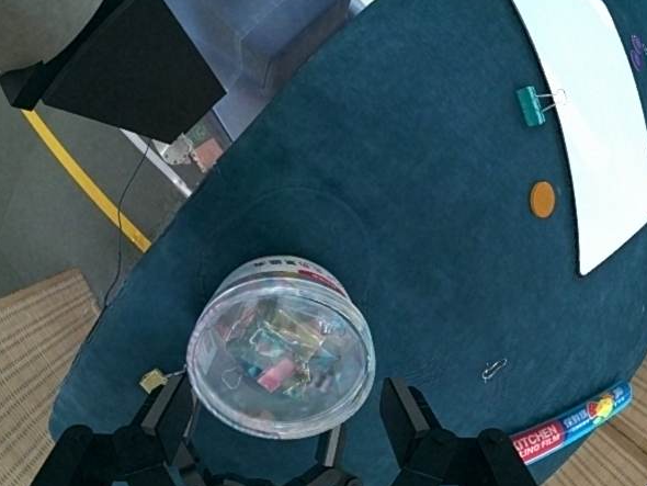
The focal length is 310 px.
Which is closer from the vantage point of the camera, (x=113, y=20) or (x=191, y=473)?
(x=191, y=473)

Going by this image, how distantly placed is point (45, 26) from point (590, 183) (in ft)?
1.605

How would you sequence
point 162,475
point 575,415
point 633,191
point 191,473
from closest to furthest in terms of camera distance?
point 162,475 < point 191,473 < point 633,191 < point 575,415

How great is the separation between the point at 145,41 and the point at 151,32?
0.011 m

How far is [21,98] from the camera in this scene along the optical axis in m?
0.139

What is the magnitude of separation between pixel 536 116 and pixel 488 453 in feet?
0.794

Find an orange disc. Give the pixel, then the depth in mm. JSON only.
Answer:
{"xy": [543, 191], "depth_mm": 215}

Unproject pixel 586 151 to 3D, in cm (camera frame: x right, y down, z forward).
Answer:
(26.5, -8.2, 21.7)

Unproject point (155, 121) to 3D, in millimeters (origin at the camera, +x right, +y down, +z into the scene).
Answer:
(-238, -172, 364)

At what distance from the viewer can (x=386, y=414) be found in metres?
0.117

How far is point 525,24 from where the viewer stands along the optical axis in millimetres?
189

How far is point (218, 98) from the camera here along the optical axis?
478mm

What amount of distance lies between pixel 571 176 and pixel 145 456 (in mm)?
349

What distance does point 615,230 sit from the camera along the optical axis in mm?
240

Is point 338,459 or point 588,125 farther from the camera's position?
point 588,125

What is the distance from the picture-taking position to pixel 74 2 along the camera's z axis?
0.114 m

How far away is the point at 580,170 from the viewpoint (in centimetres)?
21.9

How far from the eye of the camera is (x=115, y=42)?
0.181 meters

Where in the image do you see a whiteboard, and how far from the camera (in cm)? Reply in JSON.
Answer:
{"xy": [619, 131], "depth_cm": 22.0}

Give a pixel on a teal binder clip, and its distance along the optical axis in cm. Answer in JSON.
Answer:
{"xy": [528, 93], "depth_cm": 19.3}
